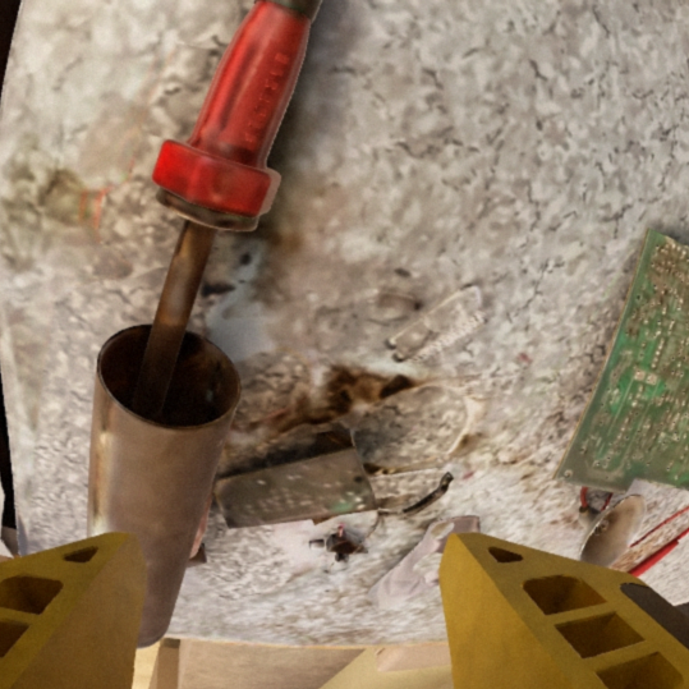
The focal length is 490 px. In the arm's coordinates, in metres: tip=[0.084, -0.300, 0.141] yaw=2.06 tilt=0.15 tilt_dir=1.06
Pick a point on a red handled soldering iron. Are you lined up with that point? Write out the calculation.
Red handled soldering iron: at (221, 180)
Spot straight below the gripper: (271, 322)
Offset right in the image ≈ -0.012 m
Offset up in the image ≈ 0.056 m
Image right, in the arm's axes = (cos(yaw), sin(yaw)) = (cos(2.06), sin(2.06)) = (-0.470, 0.883)
Image up, in the arm's axes = (-sin(yaw), cos(yaw)) = (-0.883, -0.470)
Move = offset right × image right + offset up × image up = -0.012 × (-0.470, 0.883) + 0.056 × (-0.883, -0.470) = (-0.044, -0.037) m
Target = tip + move = (0.084, -0.300) + (-0.044, -0.037) = (0.040, -0.337) m
Length of the move = √((-0.044)² + (-0.037)²) = 0.057 m
Lined up (within 0.02 m)? 0.057 ≥ 0.02, so no
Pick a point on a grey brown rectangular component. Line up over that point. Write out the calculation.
Grey brown rectangular component: at (325, 478)
Spot straight below the gripper: (271, 322)
Offset right in the image ≈ 0.018 m
Offset up in the image ≈ -0.060 m
Image right, in the arm's axes = (cos(yaw), sin(yaw)) = (cos(2.06), sin(2.06)) = (-0.470, 0.883)
Image up, in the arm's axes = (-sin(yaw), cos(yaw)) = (-0.883, -0.470)
Move = offset right × image right + offset up × image up = 0.018 × (-0.470, 0.883) + (-0.060) × (-0.883, -0.470) = (0.045, 0.044) m
Target = tip + move = (0.084, -0.300) + (0.045, 0.044) = (0.129, -0.256) m
Length of the move = √(0.045² + 0.044²) = 0.063 m
Lined up before the move (within 0.02 m)? 0.063 ≥ 0.02, so no
